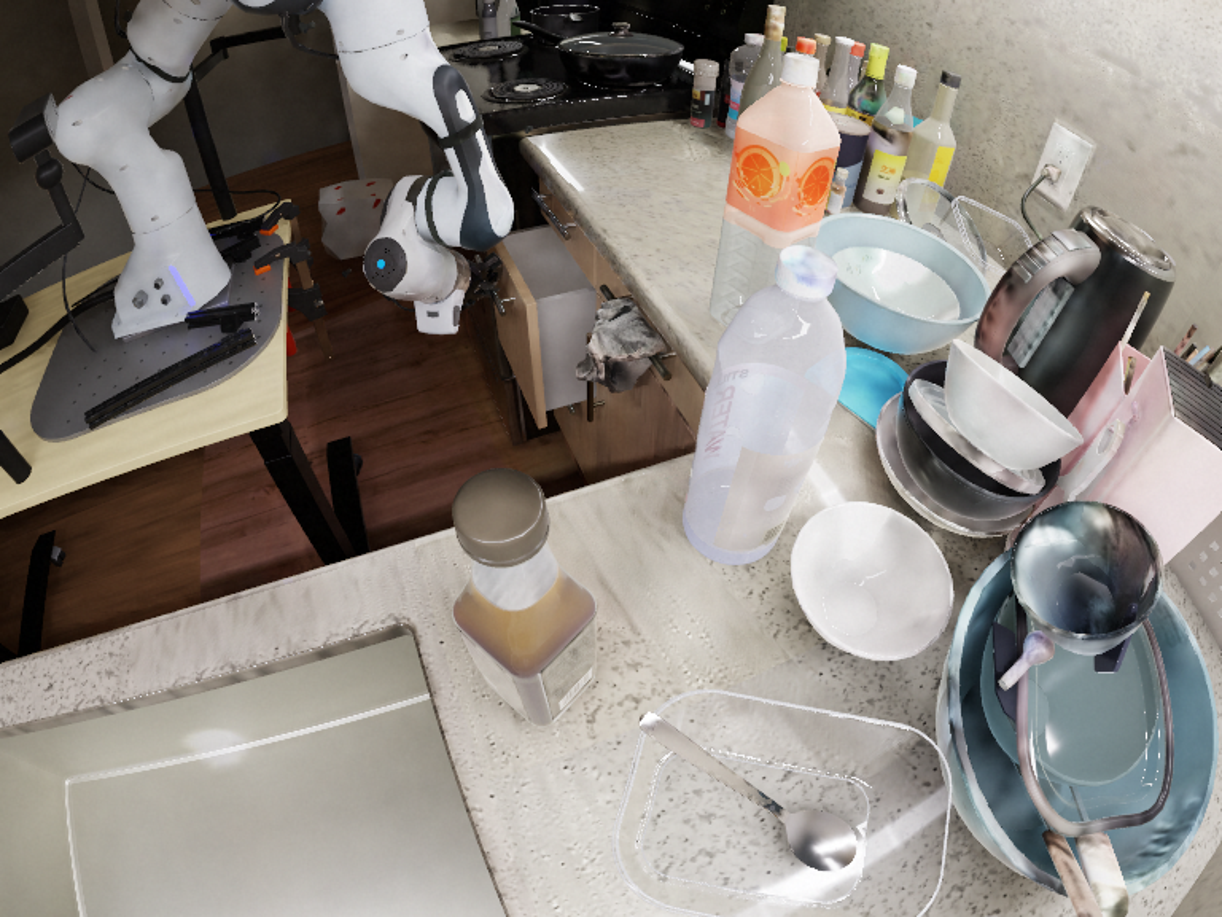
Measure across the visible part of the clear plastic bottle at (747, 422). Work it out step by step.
Real size ~ 7.8 cm
Edges: (701, 410), (820, 443)
Size in the image = sqrt((820 - 701)**2 + (443 - 410)**2) = 123 px
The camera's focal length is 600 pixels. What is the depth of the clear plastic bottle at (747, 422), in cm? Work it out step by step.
Distance from the camera = focal length * real size / size in the image = 600 * 7.8 / 123 = 38.0 cm
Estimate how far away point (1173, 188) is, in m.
0.474
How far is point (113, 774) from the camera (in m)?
0.434
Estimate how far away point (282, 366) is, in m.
0.703
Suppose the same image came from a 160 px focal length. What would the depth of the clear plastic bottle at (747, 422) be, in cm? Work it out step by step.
Distance from the camera = focal length * real size / size in the image = 160 * 7.8 / 123 = 10.1 cm
